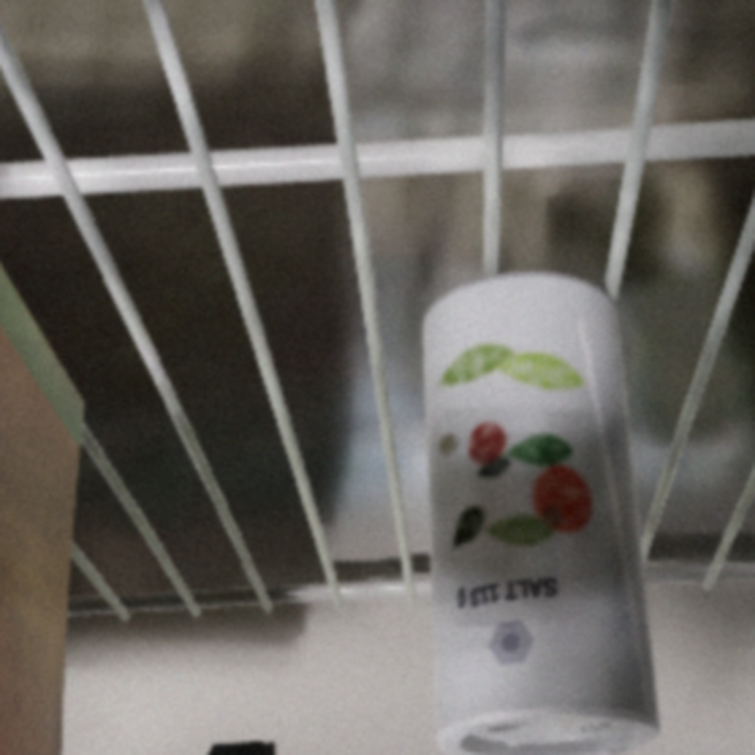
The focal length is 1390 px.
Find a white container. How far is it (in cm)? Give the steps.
Position in the image: (520, 365)
Edges: (429, 521), (637, 513)
Size in the image = sqrt((637 - 429)^2 + (521 - 513)^2) = 208 px
Physical size: about 3.9 cm
Depth = focal length * physical size / size in the image = 1390 * 3.9 / 208 = 26.1 cm
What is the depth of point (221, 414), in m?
0.525
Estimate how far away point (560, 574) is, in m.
0.246
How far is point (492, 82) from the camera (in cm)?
22.2
